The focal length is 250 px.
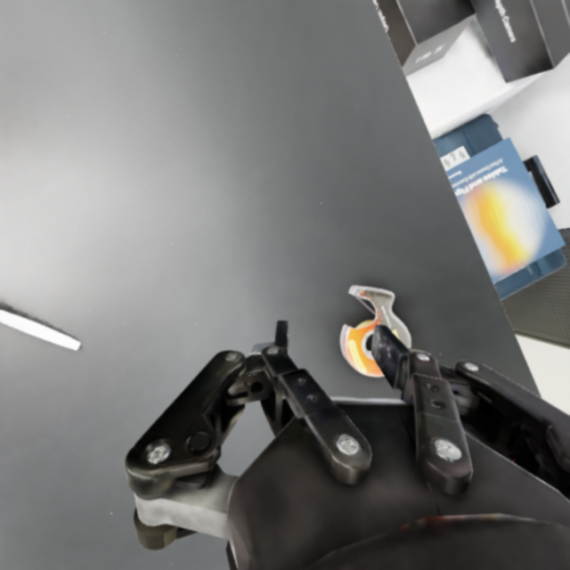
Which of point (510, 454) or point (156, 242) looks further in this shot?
point (156, 242)

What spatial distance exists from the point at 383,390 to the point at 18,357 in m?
0.38

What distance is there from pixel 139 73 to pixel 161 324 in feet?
0.81

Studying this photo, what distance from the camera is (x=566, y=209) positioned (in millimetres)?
521

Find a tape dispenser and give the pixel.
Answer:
(349, 348)

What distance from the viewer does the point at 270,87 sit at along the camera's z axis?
0.799 feet

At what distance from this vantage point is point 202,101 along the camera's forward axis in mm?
243

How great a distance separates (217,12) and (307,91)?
0.11 m

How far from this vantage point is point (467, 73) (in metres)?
0.45

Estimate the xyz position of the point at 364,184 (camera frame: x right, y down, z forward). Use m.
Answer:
(0.080, -0.101, 0.251)

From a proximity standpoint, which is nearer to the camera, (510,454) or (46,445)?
(510,454)

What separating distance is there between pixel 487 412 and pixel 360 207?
0.20 meters

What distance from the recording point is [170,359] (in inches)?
10.15

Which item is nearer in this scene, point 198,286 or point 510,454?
point 510,454

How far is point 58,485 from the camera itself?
0.865 ft

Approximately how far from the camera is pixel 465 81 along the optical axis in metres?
0.45

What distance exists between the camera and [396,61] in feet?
0.80

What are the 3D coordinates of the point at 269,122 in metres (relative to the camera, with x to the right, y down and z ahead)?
(-0.015, -0.160, 0.245)
